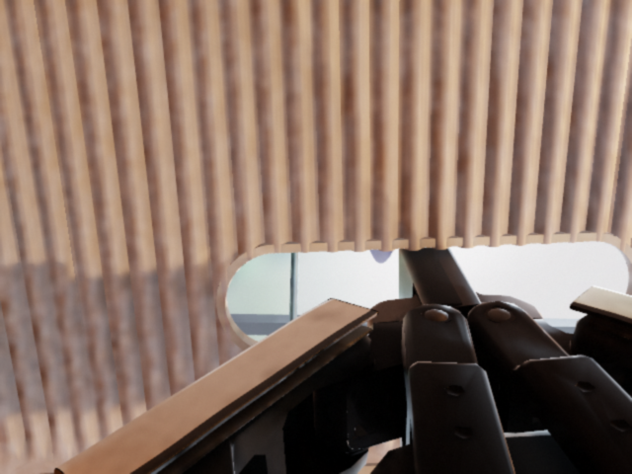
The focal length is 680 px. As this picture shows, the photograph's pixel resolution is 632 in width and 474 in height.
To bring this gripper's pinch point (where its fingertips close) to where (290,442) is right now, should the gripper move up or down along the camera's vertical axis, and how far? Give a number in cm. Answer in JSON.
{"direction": "down", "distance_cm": 2.8}

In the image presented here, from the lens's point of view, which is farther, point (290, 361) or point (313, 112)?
point (313, 112)

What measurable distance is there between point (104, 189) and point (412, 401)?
8.8cm

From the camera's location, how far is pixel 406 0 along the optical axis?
14.1cm

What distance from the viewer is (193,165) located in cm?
15.0

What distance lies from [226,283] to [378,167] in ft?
0.147

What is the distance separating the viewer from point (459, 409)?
92 mm

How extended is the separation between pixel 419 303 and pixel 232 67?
0.208 ft

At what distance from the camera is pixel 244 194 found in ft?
0.500

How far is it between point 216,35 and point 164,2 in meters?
0.012

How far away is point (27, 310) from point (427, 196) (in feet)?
0.323

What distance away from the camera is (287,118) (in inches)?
5.85

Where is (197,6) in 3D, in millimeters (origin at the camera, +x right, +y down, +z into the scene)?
(-24, -47, 139)

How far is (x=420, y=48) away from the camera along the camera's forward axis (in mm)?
143

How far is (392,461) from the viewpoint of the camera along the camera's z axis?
0.096 meters

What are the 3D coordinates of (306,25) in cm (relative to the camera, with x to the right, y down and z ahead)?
(-0.2, -4.4, 14.2)

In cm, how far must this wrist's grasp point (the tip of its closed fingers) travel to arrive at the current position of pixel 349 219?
2.8

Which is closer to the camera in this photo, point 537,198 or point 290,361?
point 290,361

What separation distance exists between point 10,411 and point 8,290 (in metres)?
0.033

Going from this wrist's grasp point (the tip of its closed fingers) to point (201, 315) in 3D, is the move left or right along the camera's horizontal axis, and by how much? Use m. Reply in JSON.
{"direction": "left", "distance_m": 0.054}

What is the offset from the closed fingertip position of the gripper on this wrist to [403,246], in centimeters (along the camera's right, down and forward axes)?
(-0.6, -0.7, -1.3)

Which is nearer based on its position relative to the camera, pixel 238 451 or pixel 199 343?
pixel 238 451

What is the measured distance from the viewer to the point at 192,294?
0.527 ft

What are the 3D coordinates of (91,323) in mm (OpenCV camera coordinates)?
(-54, 21, 162)

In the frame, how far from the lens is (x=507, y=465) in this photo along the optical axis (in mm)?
82
